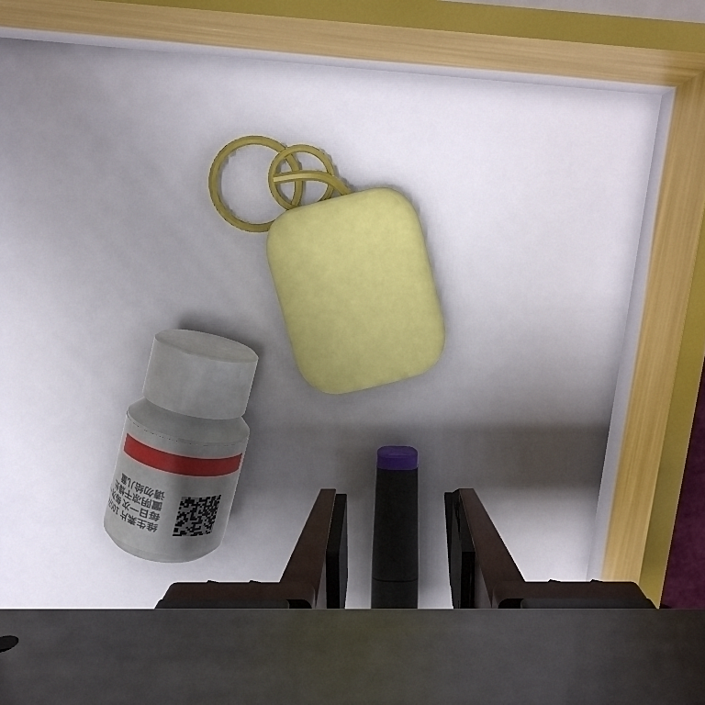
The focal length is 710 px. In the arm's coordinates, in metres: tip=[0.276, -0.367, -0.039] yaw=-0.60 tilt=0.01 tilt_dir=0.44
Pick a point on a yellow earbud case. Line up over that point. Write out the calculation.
Yellow earbud case: at (339, 315)
Going straight down, the gripper lands at: (395, 495)
Error right in the image ≈ -0.016 m
Error up in the image ≈ 0.059 m
Image right, in the arm's axes = (cos(yaw), sin(yaw)) = (cos(-0.60), sin(-0.60)) = (0.825, -0.565)
Image up, in the arm's axes = (-sin(yaw), cos(yaw)) = (0.565, 0.825)
Move = error right × image right + error up × image up = -0.016 × (0.825, -0.565) + 0.059 × (0.565, 0.825) = (0.020, 0.058) m
Goal = tip + move = (0.276, -0.367) + (0.020, 0.058) = (0.296, -0.309) m
Length of the move = √(0.020² + 0.058²) = 0.061 m
Already lined up (within 0.02 m)? 0.061 ≥ 0.02, so no
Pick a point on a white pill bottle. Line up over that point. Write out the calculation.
White pill bottle: at (184, 472)
Going straight down, the gripper lands at: (395, 495)
Error right in the image ≈ -0.060 m
Error up in the image ≈ 0.016 m
Image right, in the arm's axes = (cos(yaw), sin(yaw)) = (cos(-0.60), sin(-0.60)) = (0.825, -0.565)
Image up, in the arm's axes = (-sin(yaw), cos(yaw)) = (0.565, 0.825)
Move = error right × image right + error up × image up = -0.060 × (0.825, -0.565) + 0.016 × (0.565, 0.825) = (-0.040, 0.047) m
Goal = tip + move = (0.276, -0.367) + (-0.040, 0.047) = (0.236, -0.320) m
Length of the move = √((-0.040)² + 0.047²) = 0.062 m
Already lined up (within 0.02 m)? 0.062 ≥ 0.02, so no
